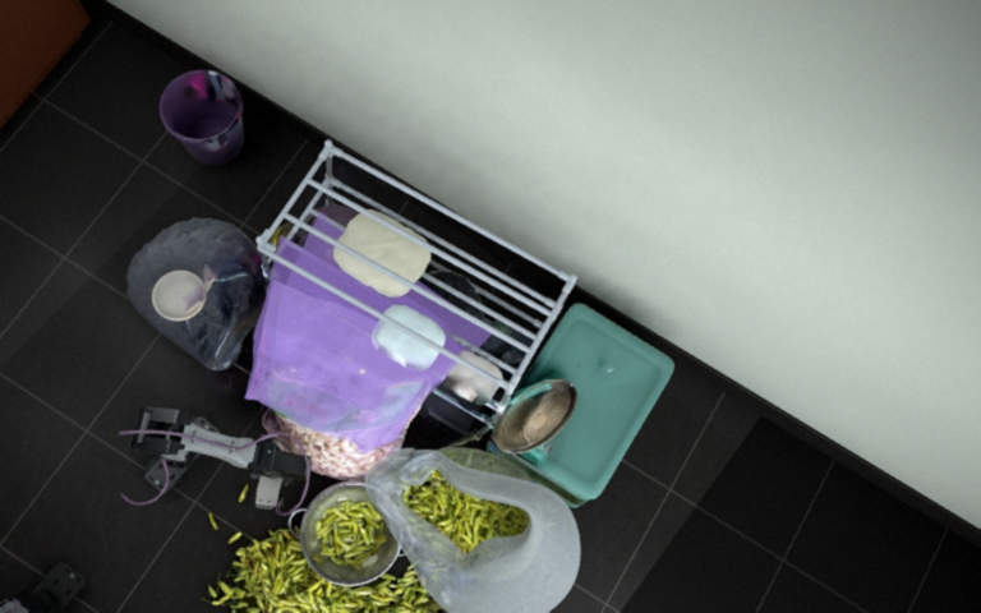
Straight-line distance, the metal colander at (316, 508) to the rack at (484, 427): 46 cm.
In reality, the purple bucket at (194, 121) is 25 cm wide.
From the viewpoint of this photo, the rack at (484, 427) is 247 cm away.
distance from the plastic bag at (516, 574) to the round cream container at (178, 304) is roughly 102 cm
